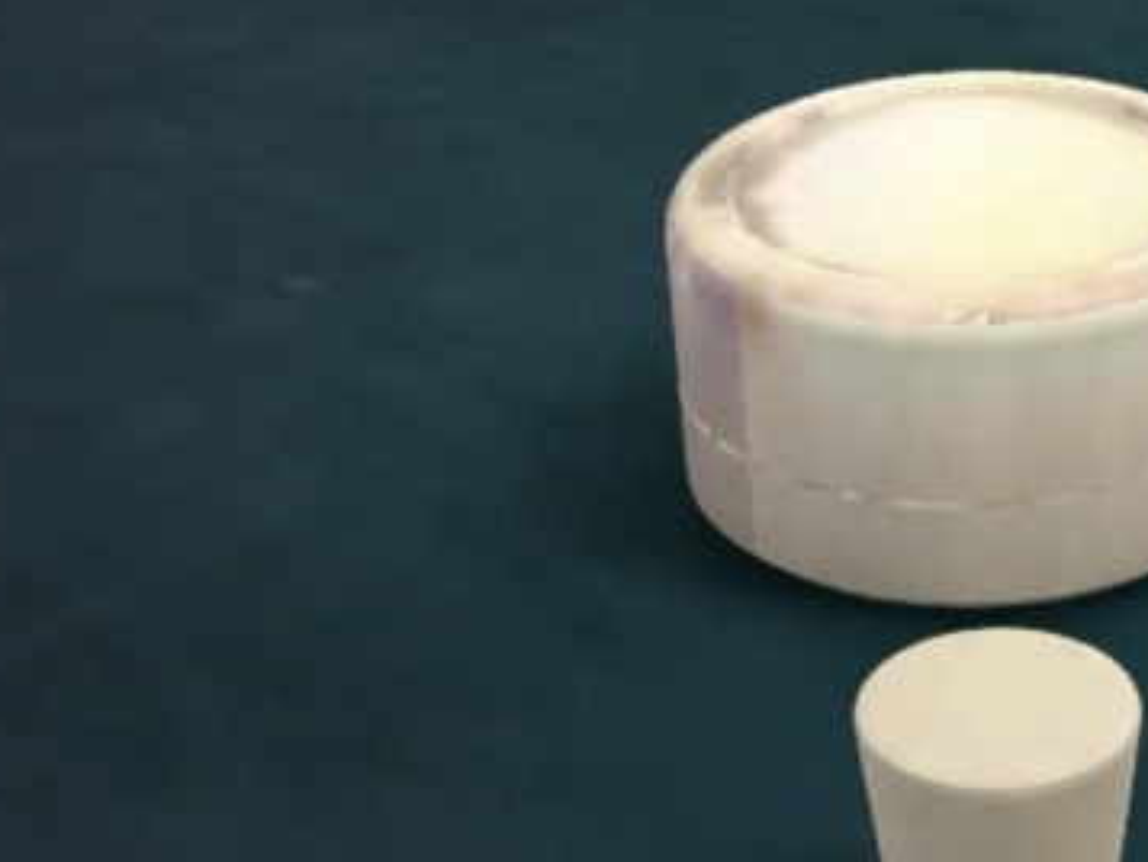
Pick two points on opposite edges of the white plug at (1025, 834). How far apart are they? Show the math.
True span: about 1.8 cm
Endpoints: (878, 834), (1122, 834)
Apparent span = 1122 - 878 = 244 px
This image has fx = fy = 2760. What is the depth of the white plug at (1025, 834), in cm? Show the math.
Depth = focal length * true span / apparent span = 2760 * 1.8 / 244 = 20.4 cm
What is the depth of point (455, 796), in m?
0.24
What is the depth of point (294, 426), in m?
0.29
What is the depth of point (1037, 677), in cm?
20.3
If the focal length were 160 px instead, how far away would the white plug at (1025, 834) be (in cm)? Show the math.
Depth = focal length * true span / apparent span = 160 * 1.8 / 244 = 1.2 cm
